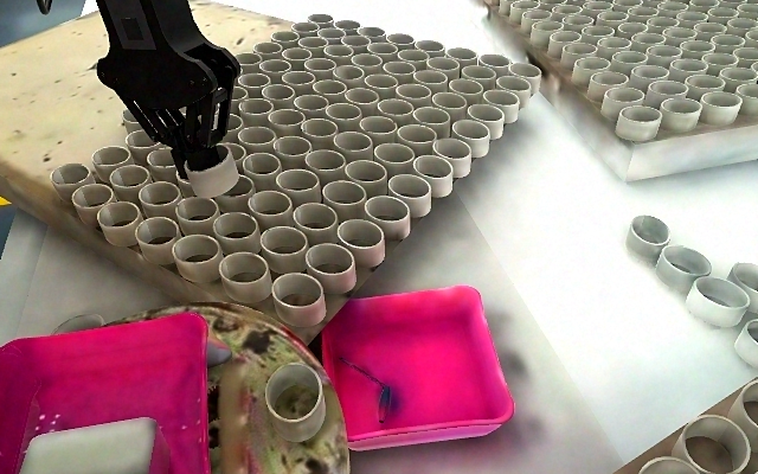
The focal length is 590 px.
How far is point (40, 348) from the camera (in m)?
0.296
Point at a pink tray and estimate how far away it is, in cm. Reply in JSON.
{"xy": [381, 333], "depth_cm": 39.7}
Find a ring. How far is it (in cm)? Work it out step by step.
Pixel: (282, 377)
Opposite edges: (288, 364), (303, 440)
Apparent size = sqrt((303 - 288)^2 + (440 - 364)^2) = 77 px
Physical size ≈ 3.8 cm
Distance from the camera = focal length * physical size / apparent size = 590 * 3.8 / 77 = 29.1 cm
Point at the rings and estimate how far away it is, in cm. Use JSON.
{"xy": [353, 87], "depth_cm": 57.2}
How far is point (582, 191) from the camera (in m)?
0.510
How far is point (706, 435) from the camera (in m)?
0.293
